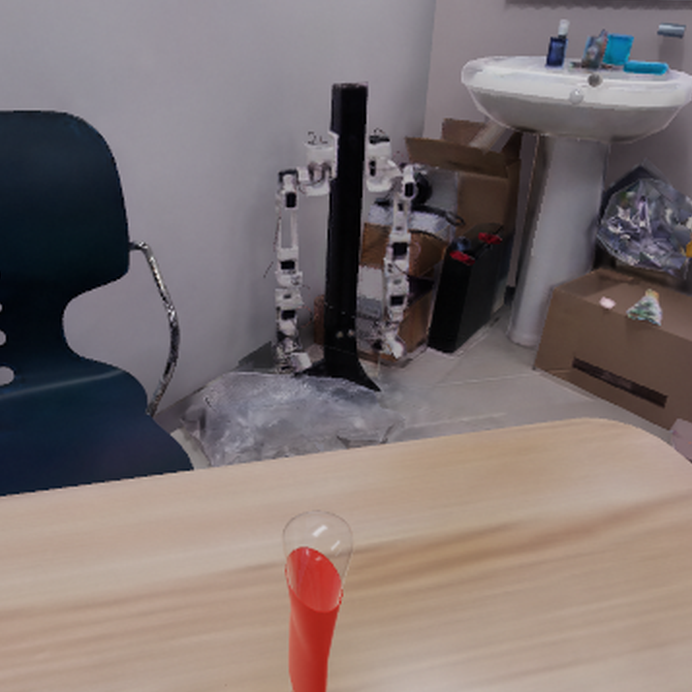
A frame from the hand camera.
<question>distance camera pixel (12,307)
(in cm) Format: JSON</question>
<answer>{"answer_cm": 94.6}</answer>
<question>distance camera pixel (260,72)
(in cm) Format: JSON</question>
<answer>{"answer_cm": 159.7}</answer>
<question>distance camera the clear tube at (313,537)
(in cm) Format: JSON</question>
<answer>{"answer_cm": 9.9}</answer>
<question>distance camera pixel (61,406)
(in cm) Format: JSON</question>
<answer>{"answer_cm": 97.9}</answer>
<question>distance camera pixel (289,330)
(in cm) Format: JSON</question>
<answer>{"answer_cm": 167.9}</answer>
